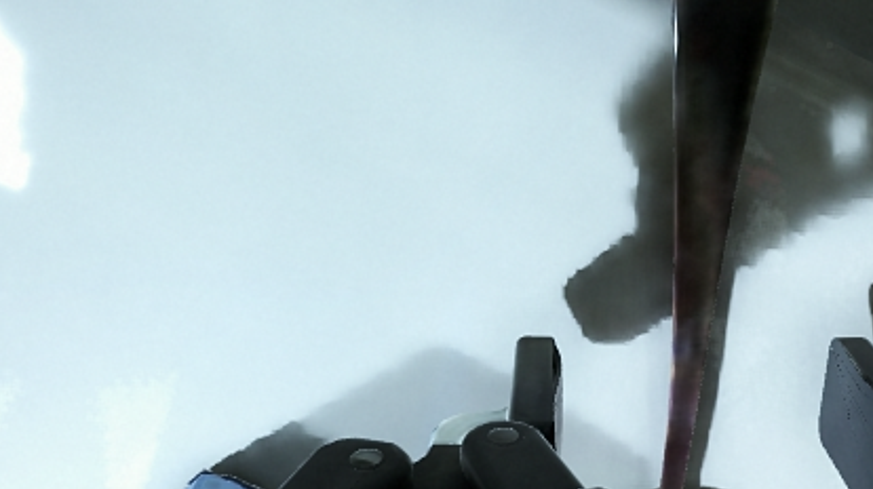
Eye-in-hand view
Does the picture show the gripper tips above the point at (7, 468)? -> Yes.
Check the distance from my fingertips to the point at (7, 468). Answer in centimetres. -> The gap is 16.1 cm.
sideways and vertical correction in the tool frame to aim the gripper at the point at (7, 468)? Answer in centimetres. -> Shift 15.5 cm to the left and 3.7 cm down.
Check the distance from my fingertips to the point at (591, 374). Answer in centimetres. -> The gap is 2.2 cm.
